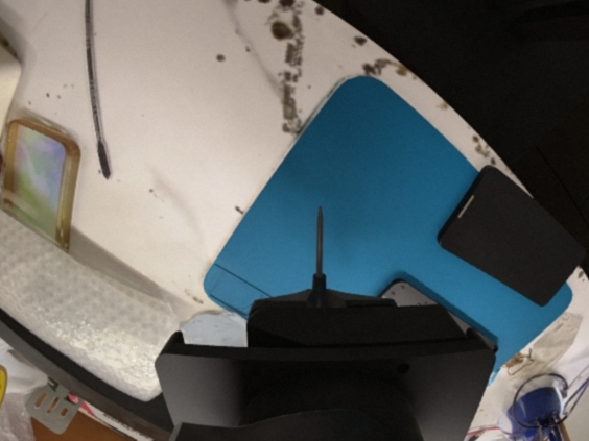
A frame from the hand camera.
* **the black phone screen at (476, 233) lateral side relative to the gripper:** Right
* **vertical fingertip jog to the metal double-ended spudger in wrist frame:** Up by 11.4 cm
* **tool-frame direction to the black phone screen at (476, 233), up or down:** Up
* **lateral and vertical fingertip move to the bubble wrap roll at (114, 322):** Left by 15.5 cm, down by 3.4 cm
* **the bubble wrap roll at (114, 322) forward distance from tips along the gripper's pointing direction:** 1.7 cm
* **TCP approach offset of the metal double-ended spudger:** 2.9 cm
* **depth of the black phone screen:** 20.7 cm
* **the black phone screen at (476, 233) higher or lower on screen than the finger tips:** Higher
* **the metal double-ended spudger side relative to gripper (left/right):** Left
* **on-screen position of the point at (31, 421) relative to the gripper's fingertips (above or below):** Below
